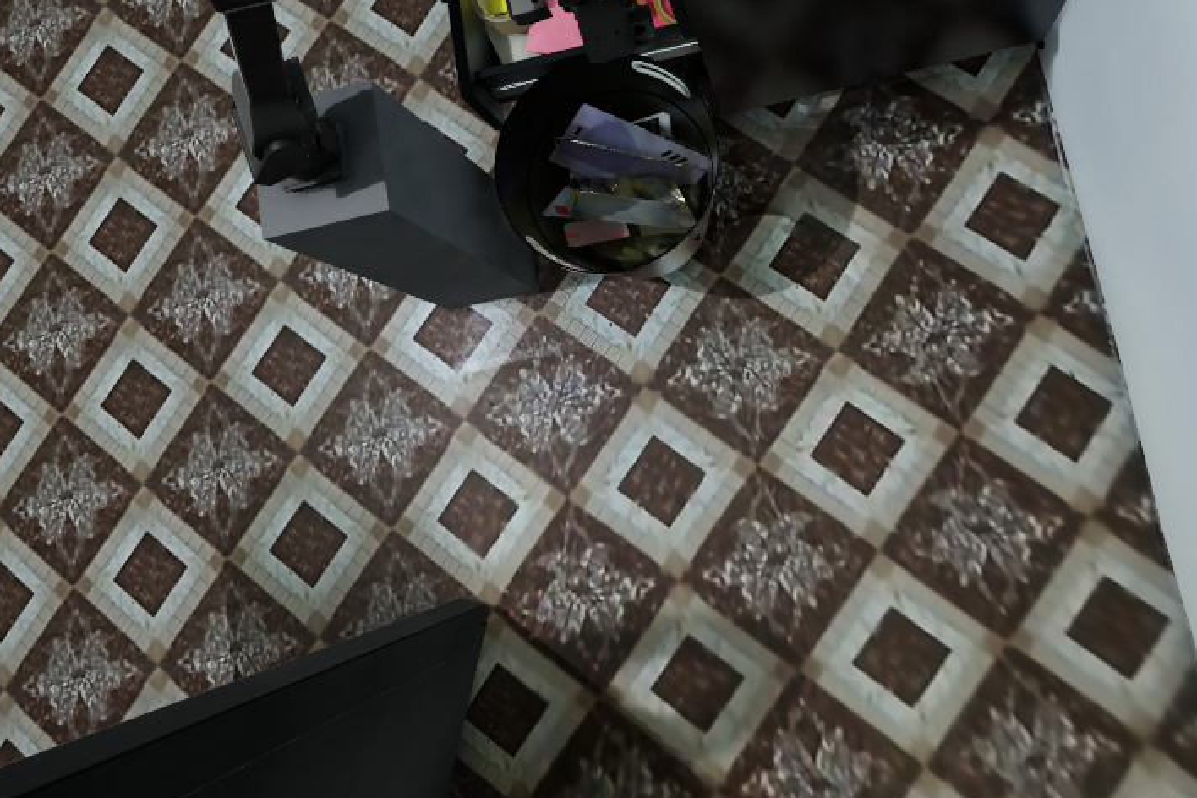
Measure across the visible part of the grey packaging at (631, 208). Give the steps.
Actual size ≈ 17.0 cm
Edge pixels: (553, 200), (679, 213)
Apparent size = √((679 - 553)² + (213 - 200)²) = 127 px
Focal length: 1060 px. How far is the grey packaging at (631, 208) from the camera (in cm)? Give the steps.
Depth = focal length × actual size / apparent size = 1060 × 17.0 / 127 = 141.9 cm
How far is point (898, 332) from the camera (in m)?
1.46
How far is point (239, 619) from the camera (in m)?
1.59
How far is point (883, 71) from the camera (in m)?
1.46
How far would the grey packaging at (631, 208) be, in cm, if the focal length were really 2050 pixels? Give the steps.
Depth = focal length × actual size / apparent size = 2050 × 17.0 / 127 = 274.4 cm
